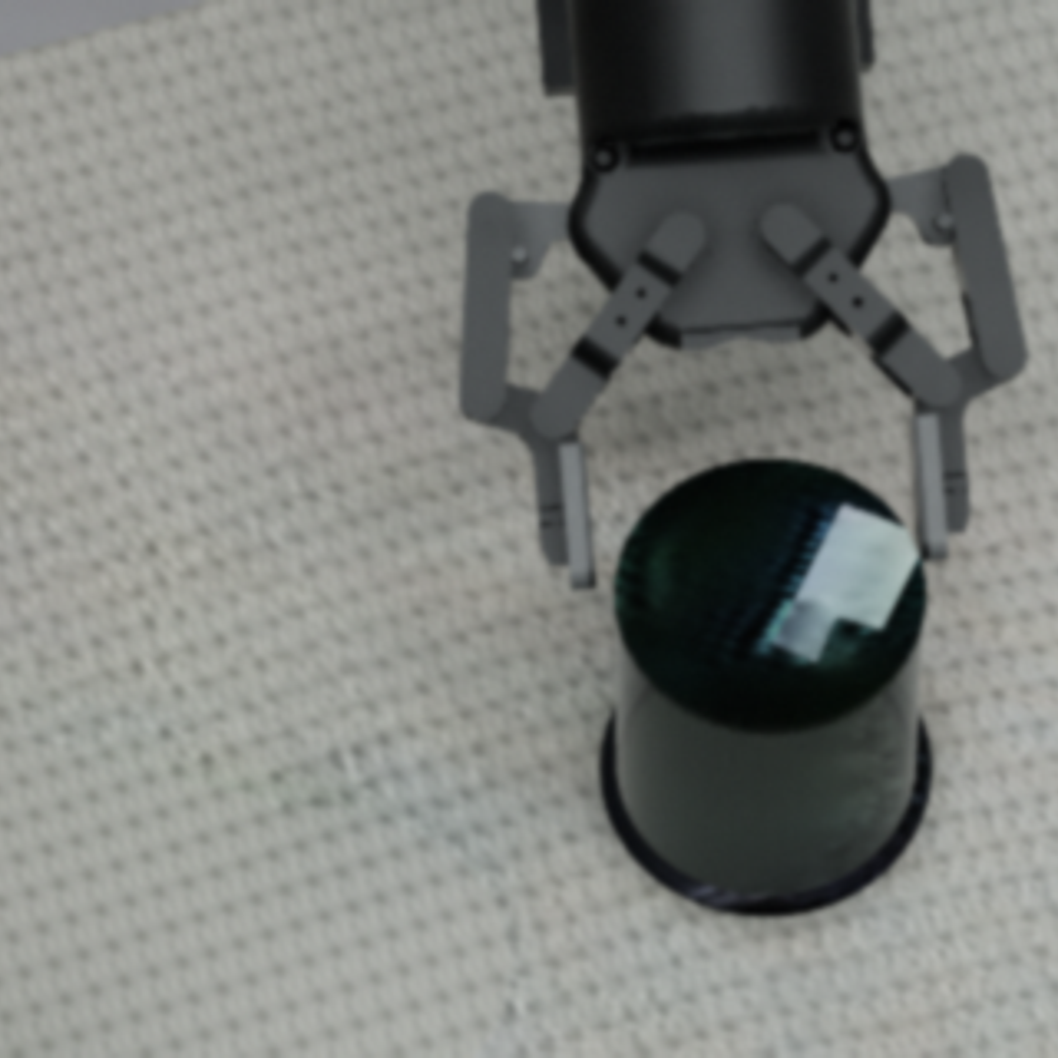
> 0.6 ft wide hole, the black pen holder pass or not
yes
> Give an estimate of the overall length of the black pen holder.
0.4 ft
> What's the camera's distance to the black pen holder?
5.0 ft
